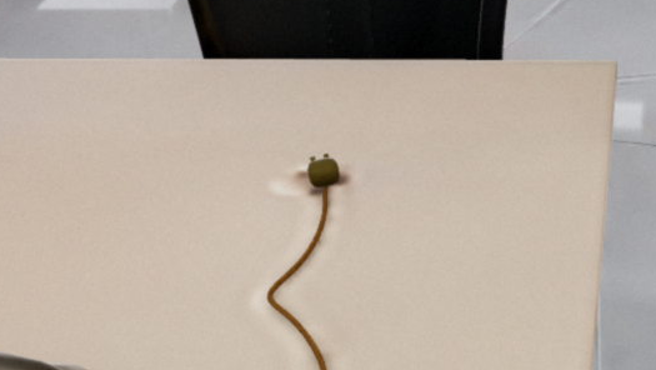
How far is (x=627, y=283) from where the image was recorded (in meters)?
2.175

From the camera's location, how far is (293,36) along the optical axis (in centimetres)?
161.0

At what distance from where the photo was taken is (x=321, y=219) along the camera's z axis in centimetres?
126.4

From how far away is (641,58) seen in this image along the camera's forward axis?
2.778 m

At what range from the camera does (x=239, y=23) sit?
5.265ft

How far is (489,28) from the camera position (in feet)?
4.966

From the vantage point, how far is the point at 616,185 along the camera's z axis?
7.901 feet
